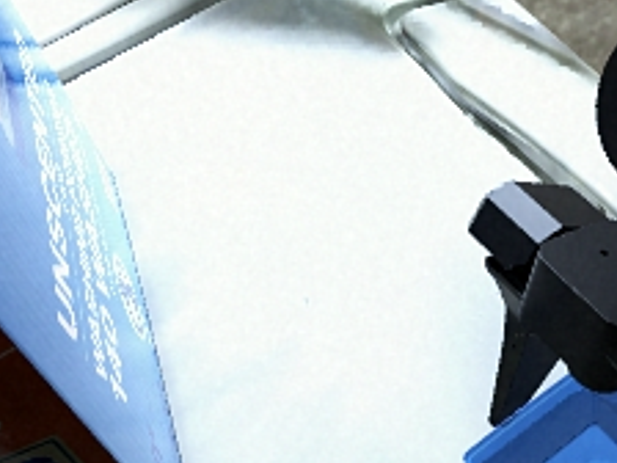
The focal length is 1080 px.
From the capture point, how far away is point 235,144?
0.726 meters

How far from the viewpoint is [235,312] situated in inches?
25.38

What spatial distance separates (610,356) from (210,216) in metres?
0.385

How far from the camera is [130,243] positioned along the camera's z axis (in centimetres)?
69.6

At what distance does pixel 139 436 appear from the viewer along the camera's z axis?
51.8 cm

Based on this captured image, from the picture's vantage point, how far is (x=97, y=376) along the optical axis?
1.578 ft

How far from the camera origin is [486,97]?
0.714 m

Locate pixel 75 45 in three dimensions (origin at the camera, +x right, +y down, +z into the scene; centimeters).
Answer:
(-17.3, -13.9, 82.4)

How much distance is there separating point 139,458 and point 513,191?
0.210 meters

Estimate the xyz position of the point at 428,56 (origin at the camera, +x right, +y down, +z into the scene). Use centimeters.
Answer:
(8.4, -12.3, 75.5)

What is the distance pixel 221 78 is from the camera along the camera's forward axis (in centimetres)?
76.8

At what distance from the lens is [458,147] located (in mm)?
680

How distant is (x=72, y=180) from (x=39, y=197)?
85 mm

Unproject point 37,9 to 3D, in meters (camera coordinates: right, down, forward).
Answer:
(-0.207, -0.171, 0.849)

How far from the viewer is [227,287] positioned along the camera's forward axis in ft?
2.156
